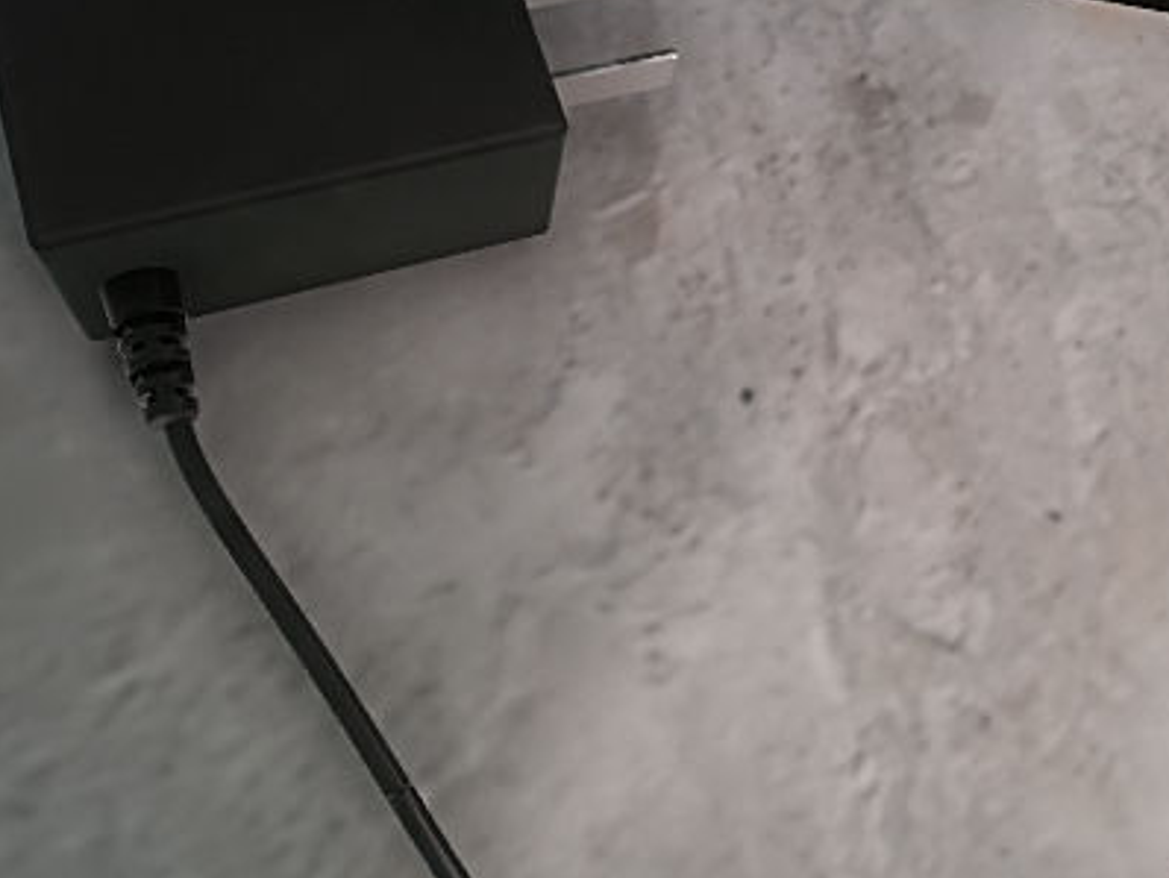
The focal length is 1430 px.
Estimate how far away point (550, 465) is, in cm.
15.0
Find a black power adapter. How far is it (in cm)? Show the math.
Position in the image: (324, 136)
Edges: (14, 186), (549, 68)
Apparent size = √((549 − 14)² + (186 − 68)²) = 548 px
Physical size ≈ 4.8 cm
Depth = focal length × physical size / apparent size = 1430 × 4.8 / 548 = 12.5 cm
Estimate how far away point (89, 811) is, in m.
0.129
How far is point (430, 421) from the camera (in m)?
0.149
